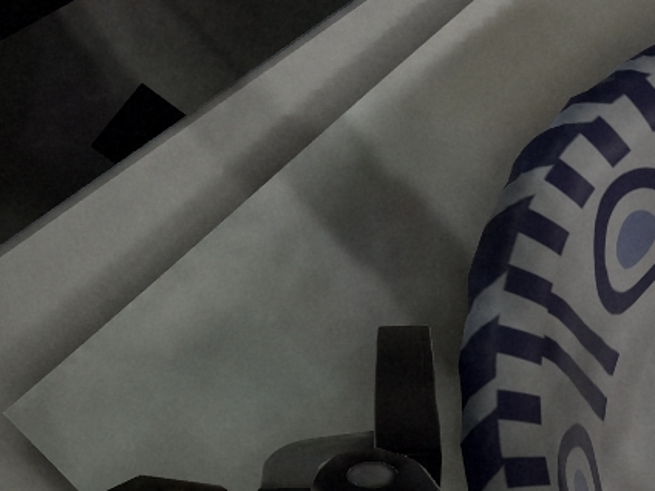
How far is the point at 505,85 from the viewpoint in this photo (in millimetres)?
194

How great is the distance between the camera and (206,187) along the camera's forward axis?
0.623 ft

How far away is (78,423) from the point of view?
0.171 metres

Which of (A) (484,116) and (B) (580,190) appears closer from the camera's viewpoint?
(B) (580,190)

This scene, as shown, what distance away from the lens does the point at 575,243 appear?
0.165 meters

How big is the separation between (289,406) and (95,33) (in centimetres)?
95.7

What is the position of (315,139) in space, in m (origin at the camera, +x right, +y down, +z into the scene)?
(-0.002, -0.016, 0.186)

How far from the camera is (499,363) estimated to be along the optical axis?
15.7cm

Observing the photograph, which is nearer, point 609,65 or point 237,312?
point 237,312

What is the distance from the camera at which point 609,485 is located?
18.2cm

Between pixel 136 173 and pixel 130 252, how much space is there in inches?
0.47

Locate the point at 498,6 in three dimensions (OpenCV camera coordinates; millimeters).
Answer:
(27, -37, 197)

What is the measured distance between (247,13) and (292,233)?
96.2cm

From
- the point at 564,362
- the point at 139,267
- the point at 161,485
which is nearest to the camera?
the point at 161,485

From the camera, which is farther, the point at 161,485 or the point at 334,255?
the point at 334,255

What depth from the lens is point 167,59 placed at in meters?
1.098

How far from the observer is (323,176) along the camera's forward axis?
18.5 cm

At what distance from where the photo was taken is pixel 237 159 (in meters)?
0.192

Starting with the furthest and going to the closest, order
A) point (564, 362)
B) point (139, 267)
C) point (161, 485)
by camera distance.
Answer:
point (139, 267)
point (564, 362)
point (161, 485)

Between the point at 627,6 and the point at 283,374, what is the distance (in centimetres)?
8.2

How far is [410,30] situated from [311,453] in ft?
0.283

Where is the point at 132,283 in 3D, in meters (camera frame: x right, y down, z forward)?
(-0.028, 0.006, 0.185)
